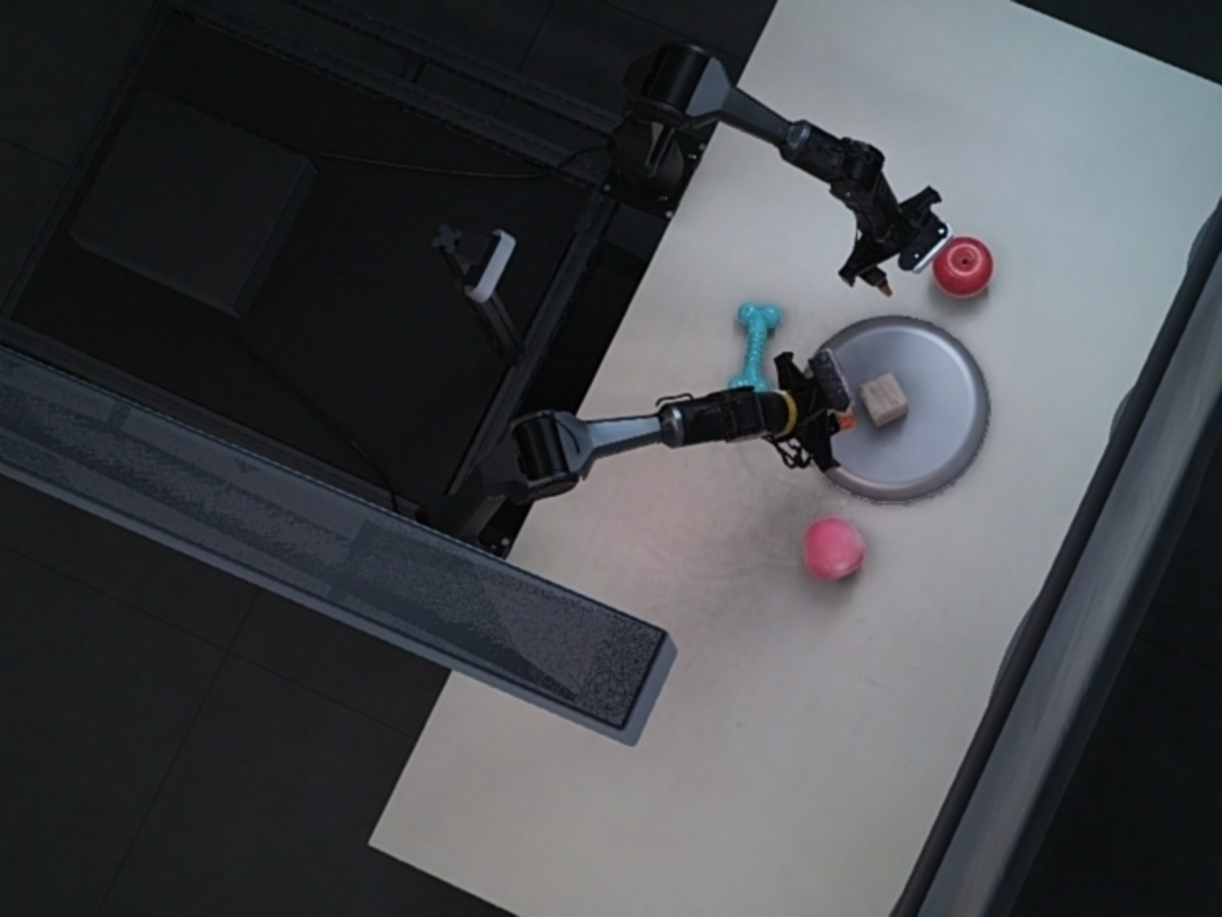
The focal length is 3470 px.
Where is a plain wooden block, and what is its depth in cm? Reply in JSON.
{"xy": [882, 390], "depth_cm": 454.2}
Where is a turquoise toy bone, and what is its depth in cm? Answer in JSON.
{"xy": [770, 317], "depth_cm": 462.3}
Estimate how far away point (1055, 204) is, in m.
4.64
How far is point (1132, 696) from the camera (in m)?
5.23
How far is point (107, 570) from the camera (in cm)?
546.7
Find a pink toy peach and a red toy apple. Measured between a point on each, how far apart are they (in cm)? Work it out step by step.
Pink toy peach: pixel (831, 551), depth ≈ 449.1 cm
Red toy apple: pixel (963, 265), depth ≈ 457.3 cm
Offset across the image ≈ 41.6 cm
Depth offset = 457.3 − 449.1 = 8.2 cm
Straight-line distance = √(offset across the image² + depth offset²) = √(41.6² + 8.2²) = 42.4 cm
